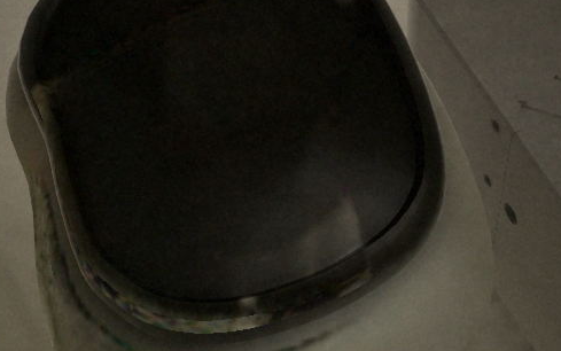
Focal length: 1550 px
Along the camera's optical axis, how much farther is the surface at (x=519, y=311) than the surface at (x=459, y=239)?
Roughly 29.8 cm farther from the camera.
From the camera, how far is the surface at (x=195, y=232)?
I'd estimate 65.8 cm.
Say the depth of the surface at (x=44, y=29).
72.1 cm or so.
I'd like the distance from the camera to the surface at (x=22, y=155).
The depth is 74.3 cm.
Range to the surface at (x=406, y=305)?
Around 68.1 cm.
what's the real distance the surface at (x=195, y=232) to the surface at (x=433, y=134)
Looks like 11.4 cm.
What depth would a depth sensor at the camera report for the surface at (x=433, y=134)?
68.5 cm from the camera.
